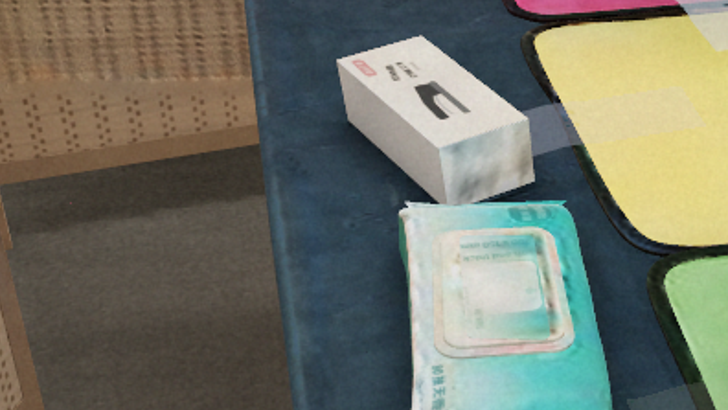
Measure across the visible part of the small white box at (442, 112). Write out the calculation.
Real span ≈ 7.2 cm
Edge pixels: (397, 163), (475, 77)
Apparent span = sqrt((475 - 397)^2 + (163 - 77)^2) = 116 px
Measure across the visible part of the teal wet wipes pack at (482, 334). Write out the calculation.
Real span ≈ 9.0 cm
Edge pixels: (412, 338), (597, 328)
Apparent span = sqrt((597 - 412)^2 + (338 - 328)^2) = 185 px
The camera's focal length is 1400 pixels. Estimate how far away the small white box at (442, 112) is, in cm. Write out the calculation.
Depth = focal length * real span / apparent span = 1400 * 7.2 / 116 = 86.9 cm
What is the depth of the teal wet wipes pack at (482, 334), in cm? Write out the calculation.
Depth = focal length * real span / apparent span = 1400 * 9.0 / 185 = 68.1 cm
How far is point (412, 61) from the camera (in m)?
0.883
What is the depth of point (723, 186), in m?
0.842
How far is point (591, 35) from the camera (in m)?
1.004
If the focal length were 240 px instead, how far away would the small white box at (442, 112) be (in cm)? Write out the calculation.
Depth = focal length * real span / apparent span = 240 * 7.2 / 116 = 14.9 cm
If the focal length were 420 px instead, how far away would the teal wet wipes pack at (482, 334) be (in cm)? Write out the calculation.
Depth = focal length * real span / apparent span = 420 * 9.0 / 185 = 20.4 cm
